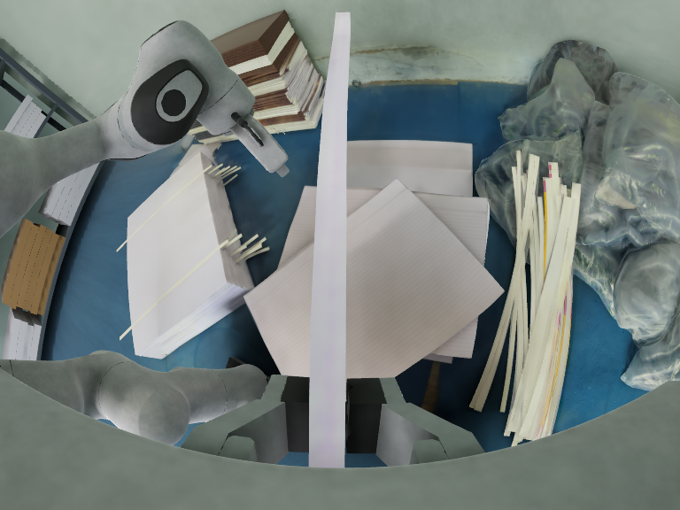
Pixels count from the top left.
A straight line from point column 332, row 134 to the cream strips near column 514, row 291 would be 58.0 cm long.
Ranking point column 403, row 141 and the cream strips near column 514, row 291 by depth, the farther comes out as point column 403, row 141.
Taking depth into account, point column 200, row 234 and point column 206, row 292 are 17.7 cm apart.
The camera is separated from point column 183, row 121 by 28.0 cm.
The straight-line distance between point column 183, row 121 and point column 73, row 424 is 33.7 cm.
